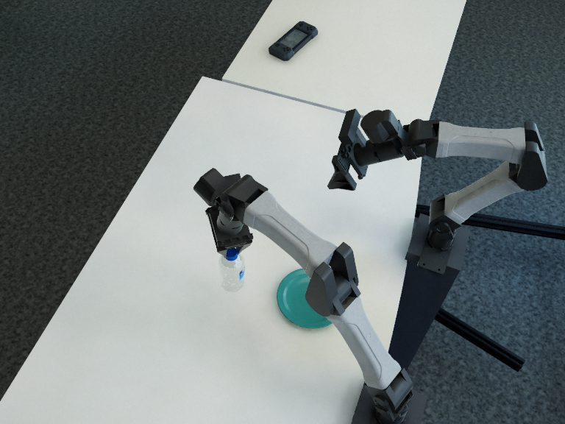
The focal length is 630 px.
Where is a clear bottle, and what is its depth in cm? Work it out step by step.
Pixel: (236, 277)
Opposite edges: (220, 274), (244, 272)
Size in the image = √((244 - 220)² + (274 - 272)²) = 24 px
Actual size ≈ 5.9 cm
Distance from the camera = focal length · actual size / size in the image = 630 · 5.9 / 24 = 154.9 cm
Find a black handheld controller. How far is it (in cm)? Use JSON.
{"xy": [296, 43], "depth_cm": 214.9}
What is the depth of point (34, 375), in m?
1.412
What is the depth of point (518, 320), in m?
2.418
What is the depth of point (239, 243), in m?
1.369
